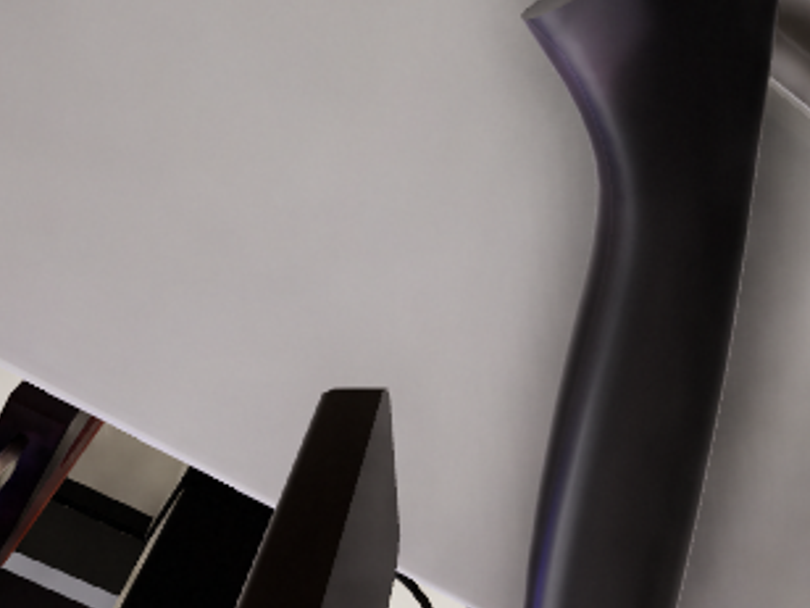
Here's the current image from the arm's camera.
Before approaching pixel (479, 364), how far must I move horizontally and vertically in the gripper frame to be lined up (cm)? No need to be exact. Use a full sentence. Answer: To center pixel (479, 364) on the tool axis, the gripper moves 2 cm left and 1 cm down.
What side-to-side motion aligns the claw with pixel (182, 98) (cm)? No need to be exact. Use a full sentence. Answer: For the fingers to line up with pixel (182, 98), the hand should shift 5 cm left.
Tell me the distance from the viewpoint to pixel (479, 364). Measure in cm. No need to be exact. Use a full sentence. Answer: From the lens, pixel (479, 364) is about 13 cm away.
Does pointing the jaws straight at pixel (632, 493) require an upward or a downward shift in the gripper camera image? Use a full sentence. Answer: As shown by the wrist cam, the gripper reaches pixel (632, 493) in aim by moving down.
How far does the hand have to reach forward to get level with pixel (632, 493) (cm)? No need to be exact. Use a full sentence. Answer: Along the gripper's pointing direction, pixel (632, 493) lies ahead of the fingertips by 2 cm.
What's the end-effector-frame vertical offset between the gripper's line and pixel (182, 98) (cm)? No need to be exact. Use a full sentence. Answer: From the hand camera's perspective, pixel (182, 98) is offset from the gripper centerline by 3 cm up.
